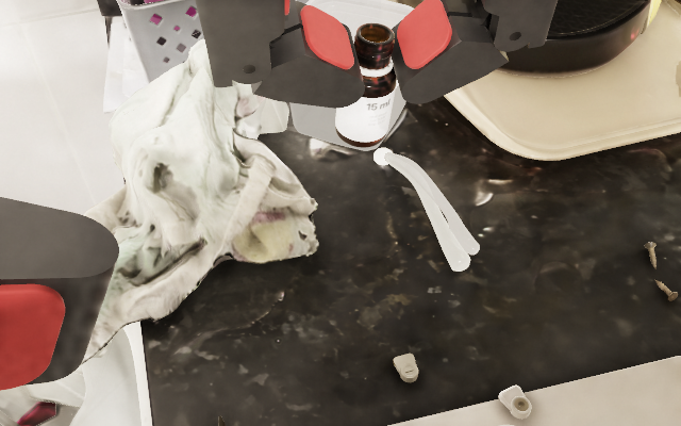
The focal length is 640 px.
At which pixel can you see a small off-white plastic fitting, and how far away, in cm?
[409,373], 32.6 cm

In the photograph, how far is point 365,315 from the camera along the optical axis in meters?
0.355

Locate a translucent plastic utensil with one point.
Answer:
[448, 238]

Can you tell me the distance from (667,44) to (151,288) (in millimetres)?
453

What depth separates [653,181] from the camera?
1.386ft

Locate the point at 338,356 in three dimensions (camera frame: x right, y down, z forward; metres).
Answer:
(-0.001, 0.075, 0.338)

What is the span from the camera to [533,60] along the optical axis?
0.488m

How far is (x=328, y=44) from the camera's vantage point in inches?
12.45

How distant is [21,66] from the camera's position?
619mm

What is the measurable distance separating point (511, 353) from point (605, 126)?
0.206m

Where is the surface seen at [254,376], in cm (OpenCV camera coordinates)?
(-4.4, 8.4, 33.1)

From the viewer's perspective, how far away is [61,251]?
0.156m

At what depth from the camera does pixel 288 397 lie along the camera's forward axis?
322 millimetres

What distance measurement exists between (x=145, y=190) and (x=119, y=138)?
5.5 cm

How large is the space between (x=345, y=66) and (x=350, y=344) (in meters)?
0.144

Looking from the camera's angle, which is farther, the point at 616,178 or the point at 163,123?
the point at 616,178

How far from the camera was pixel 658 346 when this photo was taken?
13.27 inches

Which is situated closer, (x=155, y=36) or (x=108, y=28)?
(x=155, y=36)

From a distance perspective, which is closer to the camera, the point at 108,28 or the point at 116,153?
the point at 116,153
